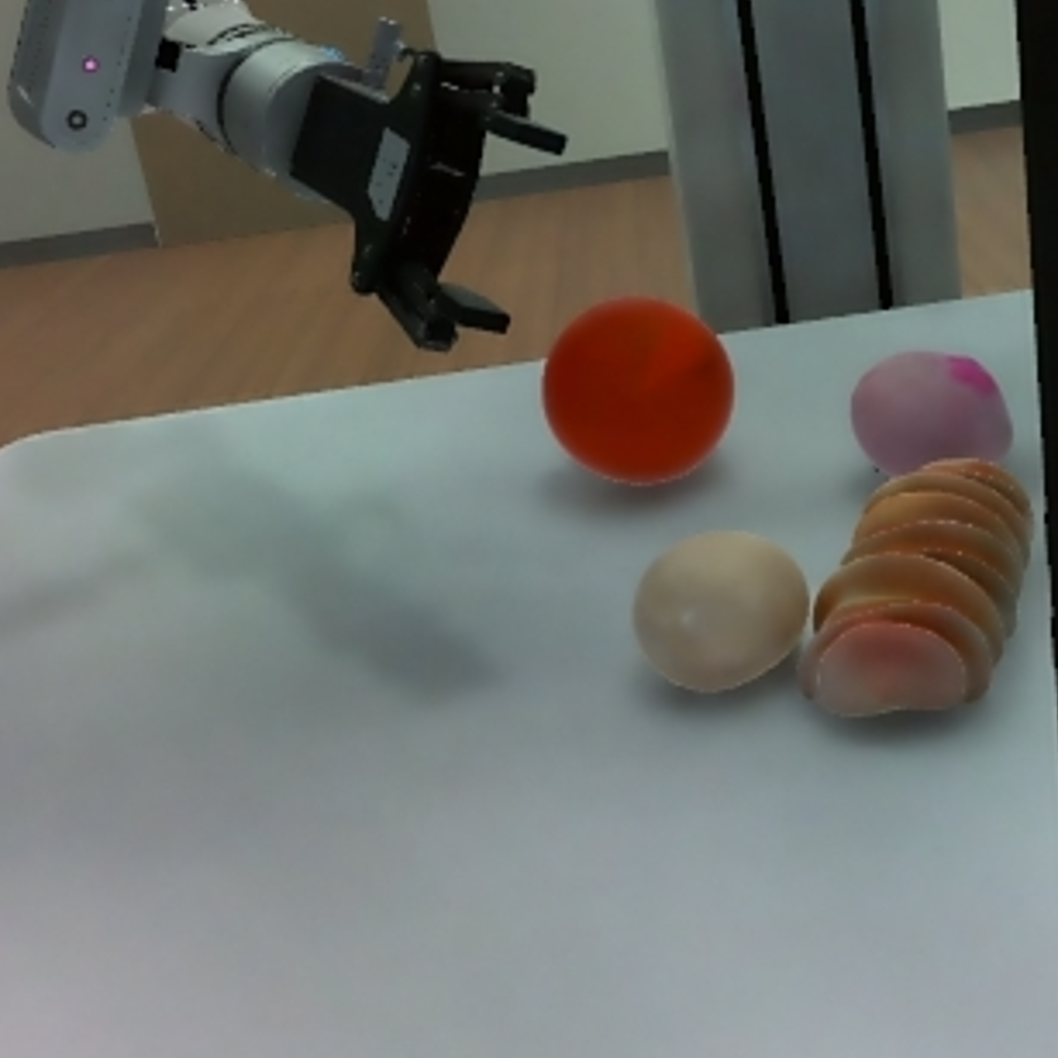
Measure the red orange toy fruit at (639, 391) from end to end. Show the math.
Physical span ≈ 8.4 cm
Opposite edges: (541, 391), (733, 391)
Apparent span = 733 - 541 = 192 px
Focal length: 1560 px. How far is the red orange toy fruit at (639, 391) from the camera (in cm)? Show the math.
Depth = focal length × physical span / apparent span = 1560 × 8.4 / 192 = 68.2 cm
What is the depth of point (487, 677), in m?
0.557
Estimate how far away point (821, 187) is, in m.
1.091
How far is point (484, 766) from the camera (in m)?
0.503
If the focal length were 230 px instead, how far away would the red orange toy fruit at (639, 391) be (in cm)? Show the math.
Depth = focal length × physical span / apparent span = 230 × 8.4 / 192 = 10.1 cm
